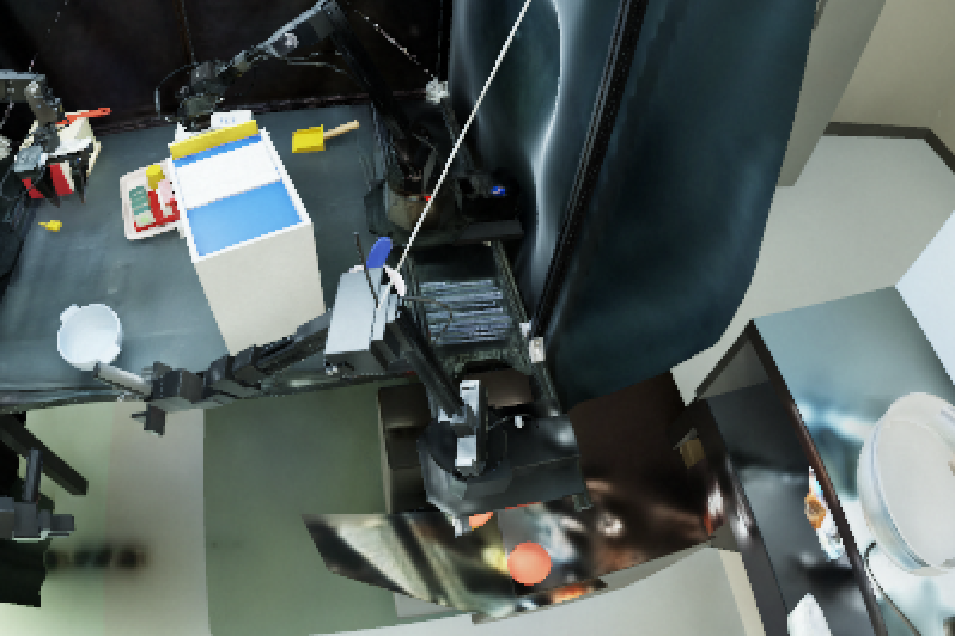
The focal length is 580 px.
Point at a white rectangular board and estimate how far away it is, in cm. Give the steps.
Location: (197, 192)
Edges: (181, 189), (272, 160)
Size in pixels = sqrt((272 - 181)**2 + (189 - 160)**2) = 96 px
Actual size ~ 14.6 cm
Distance = focal length * actual size / size in pixels = 580 * 14.6 / 96 = 88.2 cm
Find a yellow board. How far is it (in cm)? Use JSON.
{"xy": [219, 137], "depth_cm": 87.5}
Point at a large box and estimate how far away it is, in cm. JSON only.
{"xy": [276, 257], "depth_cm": 77.4}
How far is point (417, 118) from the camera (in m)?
1.347
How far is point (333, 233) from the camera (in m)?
1.089
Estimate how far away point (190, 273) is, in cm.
100.9
